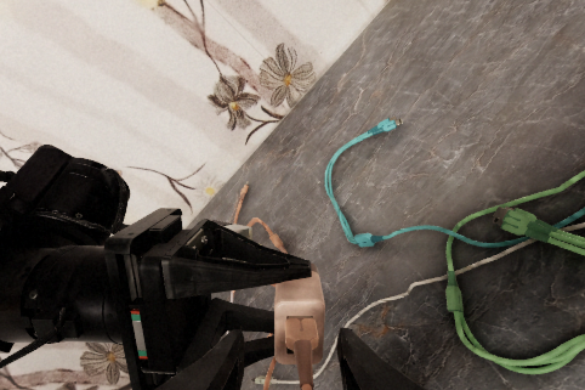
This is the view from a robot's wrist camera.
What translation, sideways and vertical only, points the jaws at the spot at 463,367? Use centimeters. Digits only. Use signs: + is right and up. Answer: [+13, -8]
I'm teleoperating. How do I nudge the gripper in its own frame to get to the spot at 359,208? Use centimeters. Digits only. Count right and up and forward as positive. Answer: [+8, +0, +22]
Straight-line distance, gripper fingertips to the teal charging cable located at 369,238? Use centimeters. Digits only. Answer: 19
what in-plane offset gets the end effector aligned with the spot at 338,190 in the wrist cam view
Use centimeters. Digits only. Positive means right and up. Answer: [+6, +2]
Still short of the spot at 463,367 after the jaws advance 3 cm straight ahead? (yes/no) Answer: Yes.
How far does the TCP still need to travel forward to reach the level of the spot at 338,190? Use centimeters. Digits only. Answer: 26
